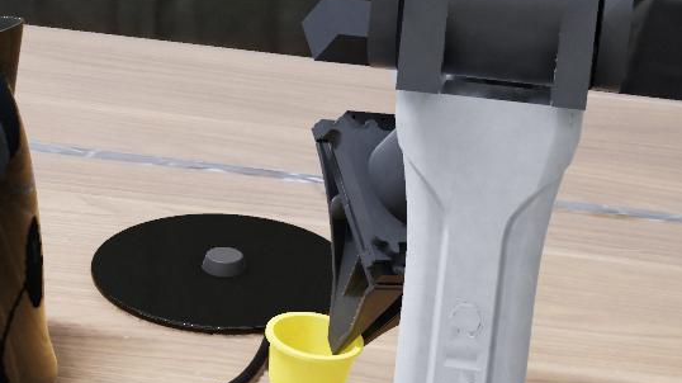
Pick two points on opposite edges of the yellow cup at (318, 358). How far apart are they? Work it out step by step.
True size ~ 4.7 cm
Opposite edges: (270, 358), (354, 358)
Size in pixels = 354 - 270 = 84 px
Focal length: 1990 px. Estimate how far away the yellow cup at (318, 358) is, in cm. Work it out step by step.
Depth = focal length * true size / size in pixels = 1990 * 4.7 / 84 = 111.3 cm
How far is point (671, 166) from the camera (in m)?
1.57
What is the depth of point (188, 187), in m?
1.46
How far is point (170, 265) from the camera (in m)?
1.32
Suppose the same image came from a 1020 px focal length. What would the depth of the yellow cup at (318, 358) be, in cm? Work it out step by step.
Depth = focal length * true size / size in pixels = 1020 * 4.7 / 84 = 57.1 cm
